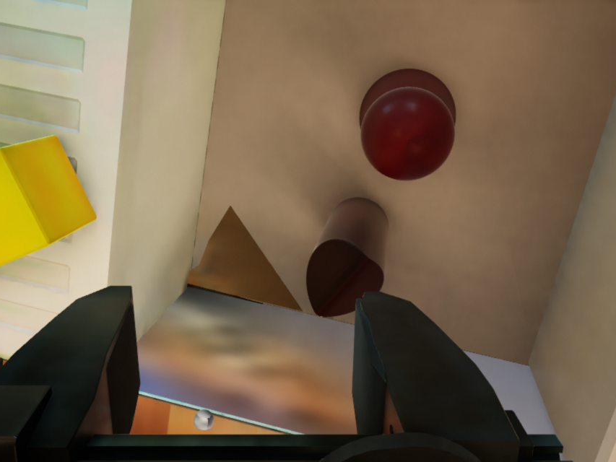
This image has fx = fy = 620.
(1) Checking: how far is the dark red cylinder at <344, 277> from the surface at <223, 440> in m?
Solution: 0.116 meters
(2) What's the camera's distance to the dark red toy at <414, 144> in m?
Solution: 0.192 meters
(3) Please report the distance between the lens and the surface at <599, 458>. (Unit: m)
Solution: 0.192 meters
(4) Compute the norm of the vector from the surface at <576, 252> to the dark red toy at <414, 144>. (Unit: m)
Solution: 0.101 meters
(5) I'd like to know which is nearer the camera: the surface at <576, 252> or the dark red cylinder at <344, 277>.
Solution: the dark red cylinder at <344, 277>
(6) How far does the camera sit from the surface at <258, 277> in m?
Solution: 0.291 meters
